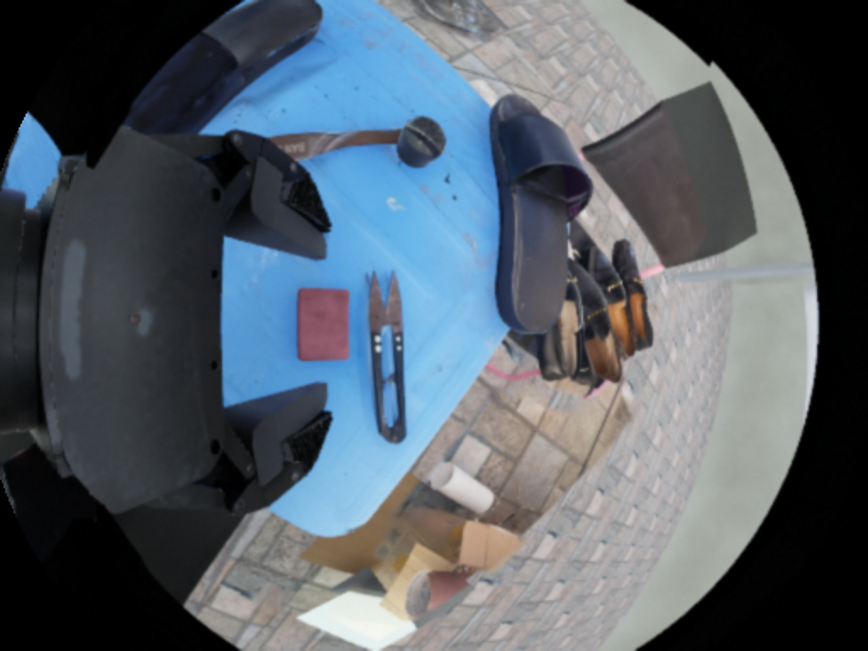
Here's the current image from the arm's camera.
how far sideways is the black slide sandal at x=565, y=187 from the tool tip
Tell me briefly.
Something like 203 millimeters right.
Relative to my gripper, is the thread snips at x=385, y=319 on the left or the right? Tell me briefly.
Hmm, right.
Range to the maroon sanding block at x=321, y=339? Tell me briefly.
About 215 millimeters.
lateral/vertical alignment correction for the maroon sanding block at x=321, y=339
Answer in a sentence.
You'd go 15 millimeters left and 13 millimeters down.
